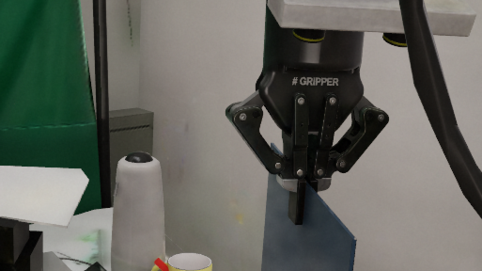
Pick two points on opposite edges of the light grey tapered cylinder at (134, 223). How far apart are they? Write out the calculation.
Physical size ≈ 9.5 cm
Opposite edges: (112, 223), (164, 223)
Size in the image = 164 - 112 = 52 px
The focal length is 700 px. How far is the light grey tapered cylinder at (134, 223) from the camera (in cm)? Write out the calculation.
Distance = focal length × physical size / size in the image = 700 × 9.5 / 52 = 127.9 cm
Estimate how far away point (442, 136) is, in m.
0.204
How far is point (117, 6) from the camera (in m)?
2.297
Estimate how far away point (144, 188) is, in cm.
129.2
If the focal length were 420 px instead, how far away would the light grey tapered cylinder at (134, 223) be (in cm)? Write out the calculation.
Distance = focal length × physical size / size in the image = 420 × 9.5 / 52 = 76.7 cm
